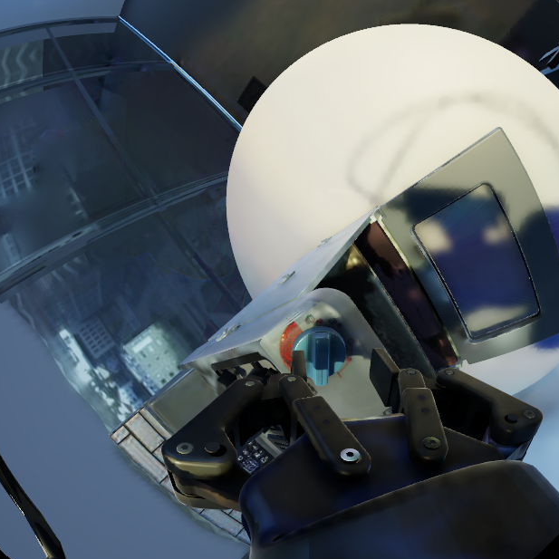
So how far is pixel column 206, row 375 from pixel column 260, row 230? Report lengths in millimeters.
411 mm.
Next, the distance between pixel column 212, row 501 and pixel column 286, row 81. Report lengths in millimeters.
564 mm.
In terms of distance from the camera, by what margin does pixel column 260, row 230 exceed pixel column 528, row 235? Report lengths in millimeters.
369 mm.
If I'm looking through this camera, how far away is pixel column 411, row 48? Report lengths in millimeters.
272 mm.
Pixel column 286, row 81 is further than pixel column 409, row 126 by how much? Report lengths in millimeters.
62 mm.
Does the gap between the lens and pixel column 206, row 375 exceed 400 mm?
No.
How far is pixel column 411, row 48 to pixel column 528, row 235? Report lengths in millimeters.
334 mm.
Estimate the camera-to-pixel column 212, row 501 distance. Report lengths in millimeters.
63 mm.
